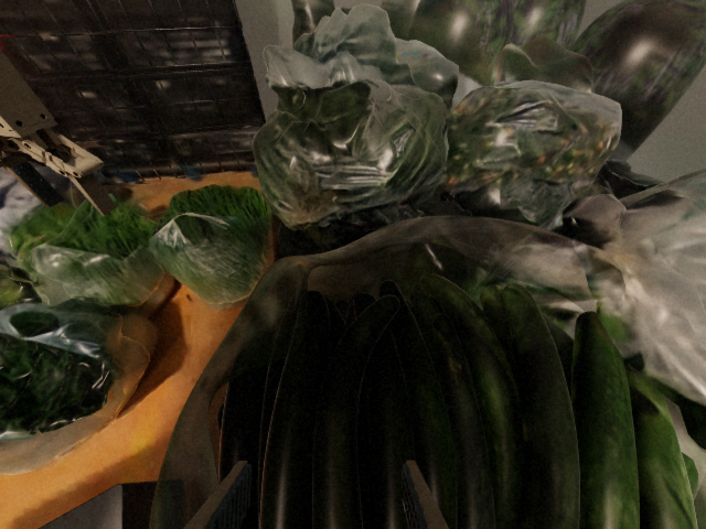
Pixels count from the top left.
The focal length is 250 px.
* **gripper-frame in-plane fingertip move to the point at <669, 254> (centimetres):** 34 to the right / 14 up
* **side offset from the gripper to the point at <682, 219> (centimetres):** 34 to the right
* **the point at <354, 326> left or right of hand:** right
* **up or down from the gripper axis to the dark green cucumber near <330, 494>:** down
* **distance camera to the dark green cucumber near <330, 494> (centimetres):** 17
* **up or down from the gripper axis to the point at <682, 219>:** up
